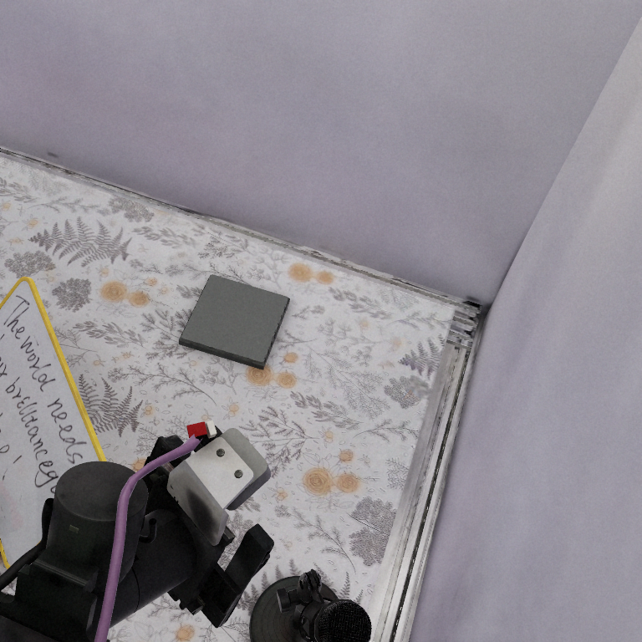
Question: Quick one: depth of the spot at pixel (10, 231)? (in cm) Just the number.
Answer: 117.7

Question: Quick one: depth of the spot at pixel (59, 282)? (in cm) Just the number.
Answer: 113.2

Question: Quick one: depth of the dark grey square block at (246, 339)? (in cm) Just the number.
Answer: 109.2

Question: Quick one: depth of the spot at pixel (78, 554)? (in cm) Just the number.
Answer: 45.2

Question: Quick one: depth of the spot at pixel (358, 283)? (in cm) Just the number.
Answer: 119.7

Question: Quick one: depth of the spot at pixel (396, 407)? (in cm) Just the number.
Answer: 107.4

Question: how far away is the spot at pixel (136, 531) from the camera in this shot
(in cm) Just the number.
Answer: 46.8

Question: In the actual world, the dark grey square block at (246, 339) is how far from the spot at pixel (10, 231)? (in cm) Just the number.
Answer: 42.7

